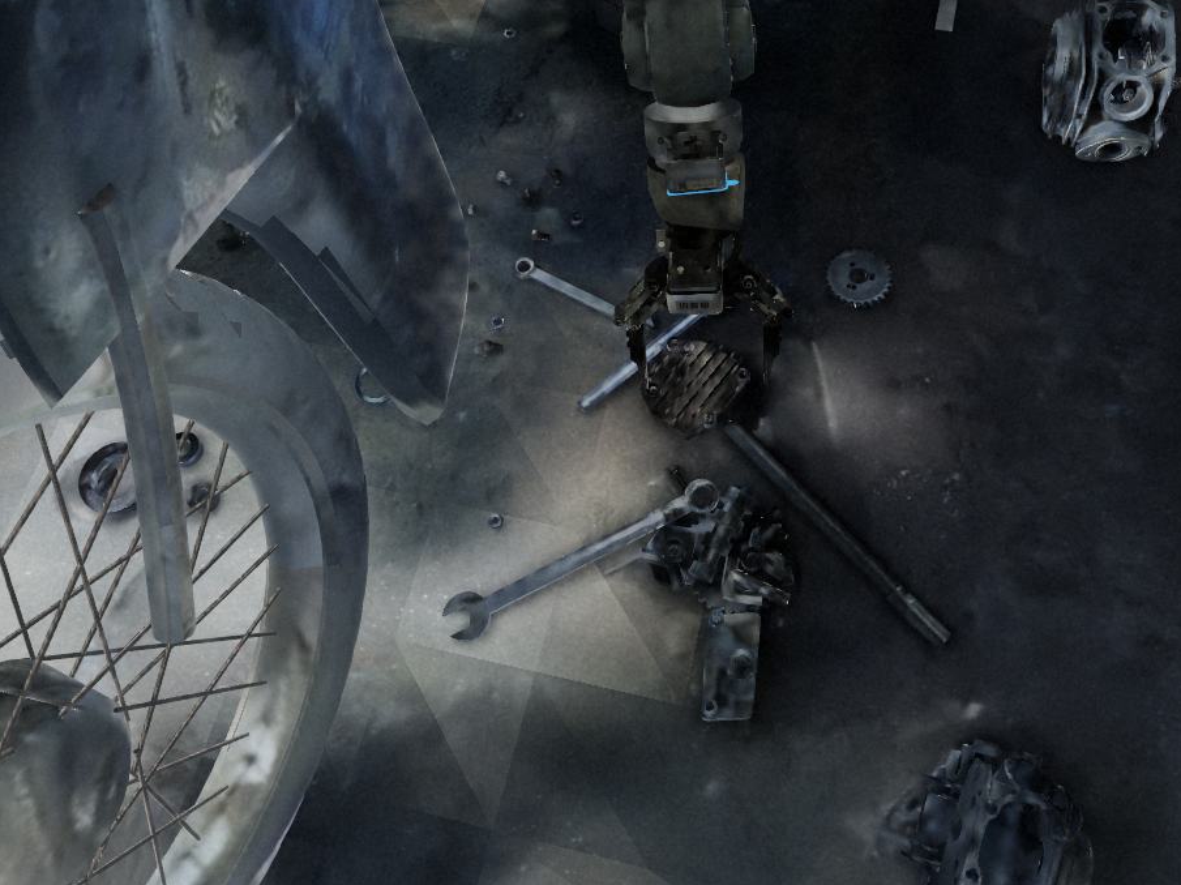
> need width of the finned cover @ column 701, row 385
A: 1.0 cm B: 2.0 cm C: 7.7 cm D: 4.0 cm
C
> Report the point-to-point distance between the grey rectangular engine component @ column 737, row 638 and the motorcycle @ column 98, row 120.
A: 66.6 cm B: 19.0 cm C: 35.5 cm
A
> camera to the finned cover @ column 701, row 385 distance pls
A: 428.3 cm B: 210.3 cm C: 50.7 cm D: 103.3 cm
D
